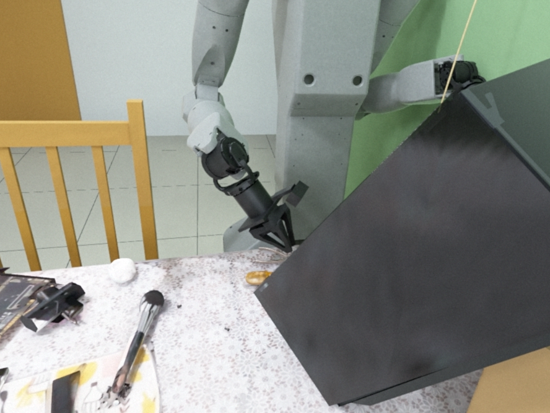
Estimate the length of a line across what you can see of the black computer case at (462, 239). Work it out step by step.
Actual span: about 23.5 cm
Endpoints: (422, 121), (504, 361)
Span in the image = sqrt((504 - 422)^2 + (361 - 121)^2) = 254 px
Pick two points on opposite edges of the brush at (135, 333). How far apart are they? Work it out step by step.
Actual span: about 14.9 cm
Endpoints: (113, 379), (157, 290)
Span in the image = sqrt((157 - 113)^2 + (379 - 290)^2) = 99 px
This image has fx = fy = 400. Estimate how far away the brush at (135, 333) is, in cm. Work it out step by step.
Depth = focal length * actual span / span in the image = 400 * 14.9 / 99 = 60.2 cm
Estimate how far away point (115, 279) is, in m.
0.709
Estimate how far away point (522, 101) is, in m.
0.389
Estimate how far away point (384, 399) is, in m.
0.497
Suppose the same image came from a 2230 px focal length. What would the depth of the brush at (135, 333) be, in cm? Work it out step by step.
Depth = focal length * actual span / span in the image = 2230 * 14.9 / 99 = 335.6 cm
